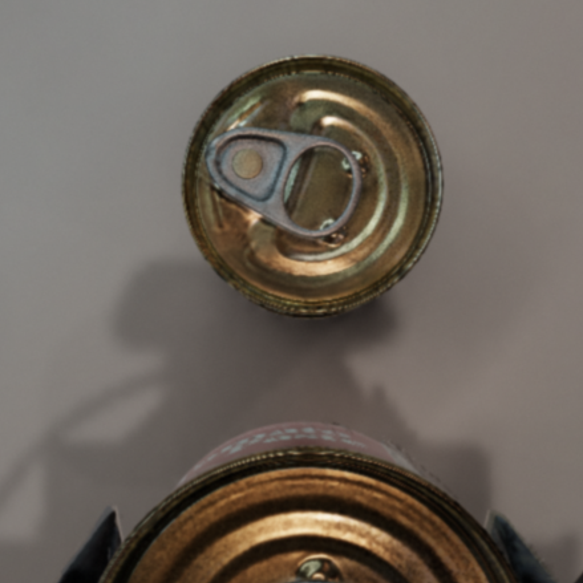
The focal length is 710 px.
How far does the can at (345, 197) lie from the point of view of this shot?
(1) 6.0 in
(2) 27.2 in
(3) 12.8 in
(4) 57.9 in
1
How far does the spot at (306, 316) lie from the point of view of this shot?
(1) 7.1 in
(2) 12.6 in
1
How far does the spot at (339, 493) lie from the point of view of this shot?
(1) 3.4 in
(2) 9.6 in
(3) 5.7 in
1
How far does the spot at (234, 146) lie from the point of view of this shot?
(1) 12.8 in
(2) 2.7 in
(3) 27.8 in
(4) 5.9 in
4
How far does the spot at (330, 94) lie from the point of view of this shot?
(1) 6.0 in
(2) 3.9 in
1
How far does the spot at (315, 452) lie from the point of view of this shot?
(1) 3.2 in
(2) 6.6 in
1
